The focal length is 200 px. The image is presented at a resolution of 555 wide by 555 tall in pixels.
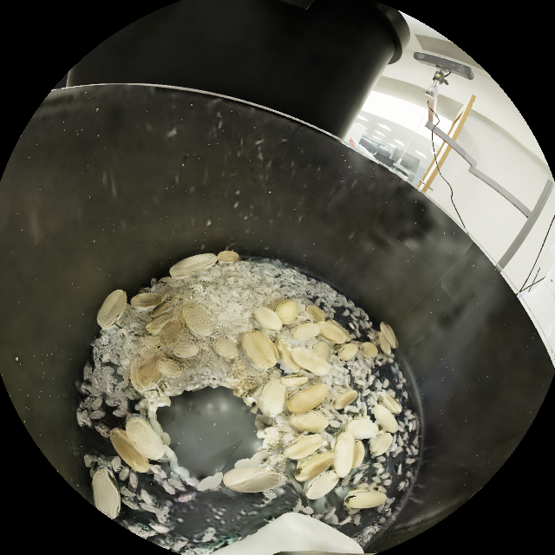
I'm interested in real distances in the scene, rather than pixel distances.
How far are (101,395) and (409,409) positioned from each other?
0.430ft

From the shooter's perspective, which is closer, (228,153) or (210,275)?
(228,153)

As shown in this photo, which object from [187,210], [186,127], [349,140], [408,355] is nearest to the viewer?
[186,127]

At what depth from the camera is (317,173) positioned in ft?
0.270

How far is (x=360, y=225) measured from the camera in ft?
0.314

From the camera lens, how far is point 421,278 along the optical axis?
8.7 cm

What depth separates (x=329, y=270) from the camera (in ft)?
0.382

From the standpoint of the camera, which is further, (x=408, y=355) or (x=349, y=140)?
(x=349, y=140)

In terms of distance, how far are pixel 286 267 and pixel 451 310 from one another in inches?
3.73

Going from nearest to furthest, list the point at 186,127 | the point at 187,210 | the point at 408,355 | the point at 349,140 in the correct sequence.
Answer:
the point at 186,127 → the point at 187,210 → the point at 408,355 → the point at 349,140

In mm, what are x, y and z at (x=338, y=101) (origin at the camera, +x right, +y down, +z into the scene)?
(27, -77, 62)

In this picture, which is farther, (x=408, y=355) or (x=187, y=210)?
(x=408, y=355)

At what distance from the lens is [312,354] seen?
7.0 cm

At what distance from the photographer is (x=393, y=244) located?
92mm

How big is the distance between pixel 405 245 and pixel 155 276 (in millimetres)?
121

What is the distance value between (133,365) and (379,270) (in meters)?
0.120

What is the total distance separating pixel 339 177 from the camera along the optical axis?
8.3 centimetres

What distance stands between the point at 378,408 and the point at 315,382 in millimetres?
33

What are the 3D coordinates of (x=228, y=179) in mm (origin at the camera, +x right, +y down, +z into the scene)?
(-20, -40, 74)

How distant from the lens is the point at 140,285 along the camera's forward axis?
72mm

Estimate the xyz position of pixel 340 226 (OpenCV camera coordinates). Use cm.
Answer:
(3.3, -2.6, 9.9)

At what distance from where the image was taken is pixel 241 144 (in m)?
0.065

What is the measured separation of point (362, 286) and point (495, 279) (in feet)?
0.252
